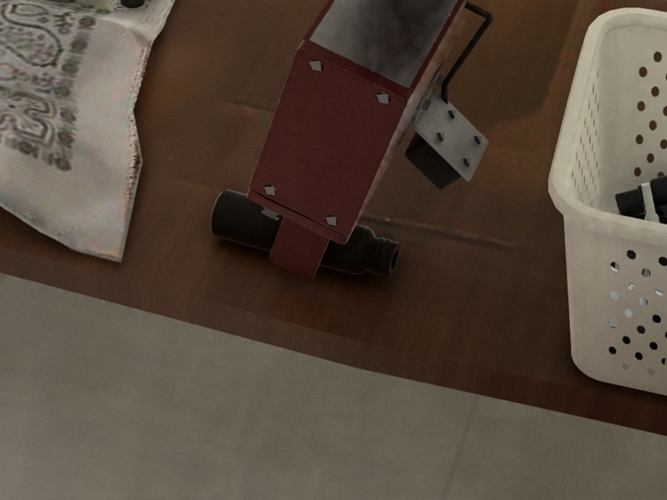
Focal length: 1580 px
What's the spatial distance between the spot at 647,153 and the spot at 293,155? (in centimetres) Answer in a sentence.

The estimated distance from the spot at 293,155 to the spot at 647,153 is 23 centimetres.

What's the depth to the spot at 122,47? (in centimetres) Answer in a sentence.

In camera coordinates, the spot at 122,47 has a depth of 83 centimetres.

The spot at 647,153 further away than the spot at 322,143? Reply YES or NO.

YES

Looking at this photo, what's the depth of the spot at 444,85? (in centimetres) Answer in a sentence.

From the lens, the spot at 444,85 is about 67 centimetres away.

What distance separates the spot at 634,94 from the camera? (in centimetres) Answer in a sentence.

From where the picture was taken, the spot at 634,94 is about 74 centimetres away.

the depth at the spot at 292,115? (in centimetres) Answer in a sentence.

The distance between the camera and the spot at 292,115 comes out to 58 centimetres.

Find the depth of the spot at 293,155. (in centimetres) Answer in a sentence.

The depth of the spot at 293,155 is 59 centimetres.

